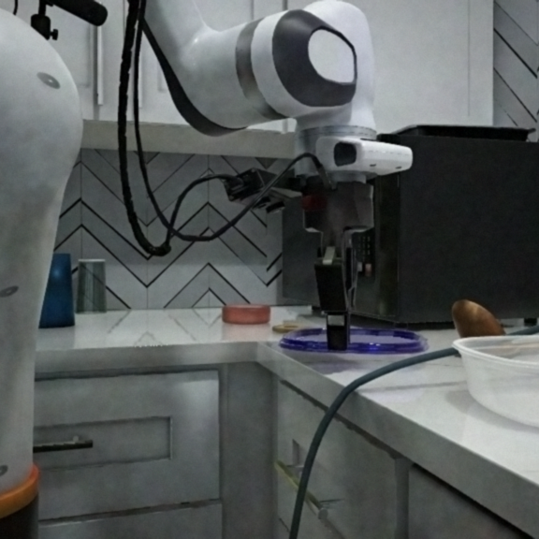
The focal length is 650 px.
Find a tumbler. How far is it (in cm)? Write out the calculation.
Position in the image: (89, 303)
Edge pixels: (90, 259), (90, 314)
Span in pixels = 314 − 259 = 55 px
Real span ≈ 11.8 cm
Distance from the camera = focal length × real span / span in pixels = 650 × 11.8 / 55 = 139.5 cm
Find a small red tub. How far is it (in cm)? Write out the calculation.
Position in the image: (239, 314)
Edge pixels: (221, 313), (270, 313)
Span in pixels = 270 − 221 = 49 px
Real span ≈ 9.0 cm
Distance from the camera = focal length × real span / span in pixels = 650 × 9.0 / 49 = 119.4 cm
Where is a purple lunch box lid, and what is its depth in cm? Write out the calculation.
Position in the image: (414, 342)
Edge pixels: (280, 339), (427, 342)
Span in pixels = √((427 − 280)² + (342 − 339)²) = 147 px
Real span ≈ 16.4 cm
Distance from the camera = focal length × real span / span in pixels = 650 × 16.4 / 147 = 72.5 cm
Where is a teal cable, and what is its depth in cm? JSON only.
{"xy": [426, 357], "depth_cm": 60.0}
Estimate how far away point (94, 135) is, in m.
1.319
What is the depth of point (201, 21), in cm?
64.7
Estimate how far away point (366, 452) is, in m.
0.597
